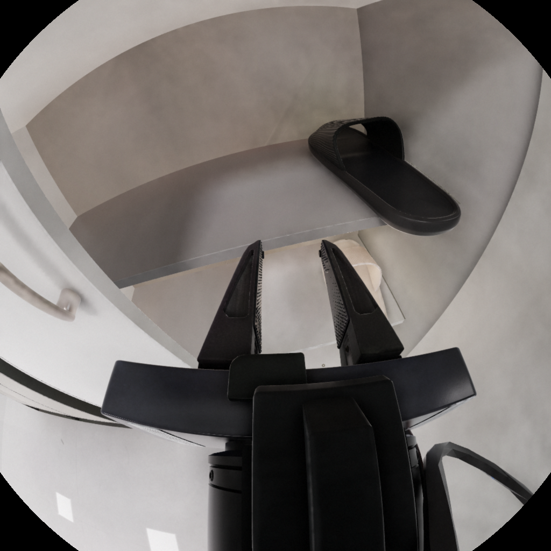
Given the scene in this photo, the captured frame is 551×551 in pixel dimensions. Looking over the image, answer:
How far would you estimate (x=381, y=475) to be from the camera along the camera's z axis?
24 mm

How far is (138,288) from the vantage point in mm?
526

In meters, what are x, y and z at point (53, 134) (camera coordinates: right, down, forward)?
(-0.380, -0.240, 0.213)

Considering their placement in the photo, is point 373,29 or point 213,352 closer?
point 213,352

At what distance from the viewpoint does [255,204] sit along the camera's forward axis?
0.731ft

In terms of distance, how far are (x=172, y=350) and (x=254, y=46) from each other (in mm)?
379

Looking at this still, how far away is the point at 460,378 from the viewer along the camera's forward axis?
0.047m

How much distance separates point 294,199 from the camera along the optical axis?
0.218 meters

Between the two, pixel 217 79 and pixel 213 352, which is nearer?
pixel 213 352

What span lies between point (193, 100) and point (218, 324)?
0.344 meters

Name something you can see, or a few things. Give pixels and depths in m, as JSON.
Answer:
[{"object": "black slipper", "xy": [393, 195], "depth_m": 0.183}]

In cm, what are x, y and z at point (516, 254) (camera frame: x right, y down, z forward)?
(17.1, -1.5, 10.1)

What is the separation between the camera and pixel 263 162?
0.290 metres

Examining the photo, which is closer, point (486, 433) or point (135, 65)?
point (486, 433)

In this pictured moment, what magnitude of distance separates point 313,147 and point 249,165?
8.8 cm

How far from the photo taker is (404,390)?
48 millimetres

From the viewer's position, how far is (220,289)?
0.481 m

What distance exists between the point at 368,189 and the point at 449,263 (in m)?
0.146
